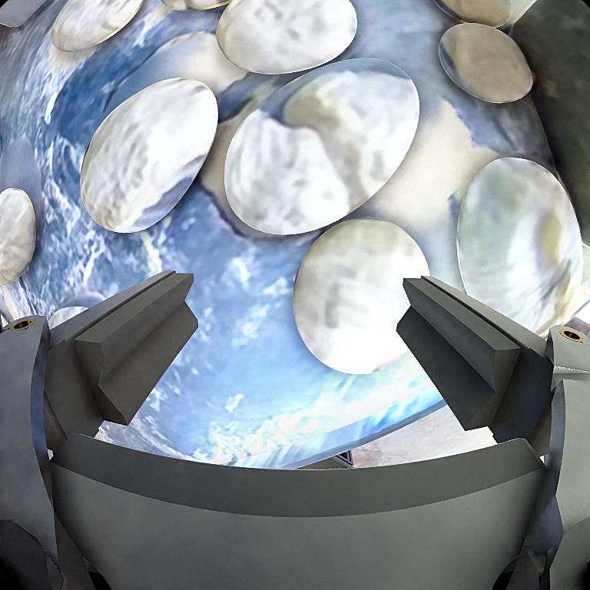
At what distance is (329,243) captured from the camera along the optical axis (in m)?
0.141

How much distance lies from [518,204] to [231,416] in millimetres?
233

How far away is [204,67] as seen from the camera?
0.127 meters

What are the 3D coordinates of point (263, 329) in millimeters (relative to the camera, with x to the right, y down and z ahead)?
(-20, 21, 173)

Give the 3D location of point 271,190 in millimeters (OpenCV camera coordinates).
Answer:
(-11, -51, 130)

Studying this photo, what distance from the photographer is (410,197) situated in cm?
14.6

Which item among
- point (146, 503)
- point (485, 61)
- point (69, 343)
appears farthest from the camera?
point (485, 61)

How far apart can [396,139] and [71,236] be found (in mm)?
222

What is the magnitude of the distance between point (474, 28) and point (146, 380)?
0.244 meters

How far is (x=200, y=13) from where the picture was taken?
0.372ft

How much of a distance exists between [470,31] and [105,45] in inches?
9.91

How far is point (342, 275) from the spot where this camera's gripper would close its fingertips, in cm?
3.7

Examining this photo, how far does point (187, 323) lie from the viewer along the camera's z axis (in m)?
0.094

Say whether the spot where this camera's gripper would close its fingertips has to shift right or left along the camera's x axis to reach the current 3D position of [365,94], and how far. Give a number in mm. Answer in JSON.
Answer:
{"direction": "right", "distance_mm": 33}

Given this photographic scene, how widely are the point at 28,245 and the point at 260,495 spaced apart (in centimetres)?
24.9

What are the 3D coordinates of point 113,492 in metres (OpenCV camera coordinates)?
(-0.016, 0.017, 0.017)

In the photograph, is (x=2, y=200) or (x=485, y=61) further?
(x=2, y=200)

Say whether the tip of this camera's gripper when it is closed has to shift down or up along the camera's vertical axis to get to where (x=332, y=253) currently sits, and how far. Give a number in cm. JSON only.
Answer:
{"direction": "up", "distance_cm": 2.0}

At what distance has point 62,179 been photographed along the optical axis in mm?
149

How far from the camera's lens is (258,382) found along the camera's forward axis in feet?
0.604

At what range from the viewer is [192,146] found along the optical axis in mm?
127

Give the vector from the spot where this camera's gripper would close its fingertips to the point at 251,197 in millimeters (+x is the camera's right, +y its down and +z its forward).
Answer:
(-23, -47, 22)

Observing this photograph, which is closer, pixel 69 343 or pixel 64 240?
pixel 69 343

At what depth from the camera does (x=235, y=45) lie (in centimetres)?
10.8

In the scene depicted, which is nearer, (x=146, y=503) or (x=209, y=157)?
(x=146, y=503)

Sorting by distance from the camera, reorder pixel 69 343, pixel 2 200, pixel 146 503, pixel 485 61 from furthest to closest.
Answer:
pixel 2 200
pixel 485 61
pixel 69 343
pixel 146 503

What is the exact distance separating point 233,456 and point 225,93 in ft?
0.870
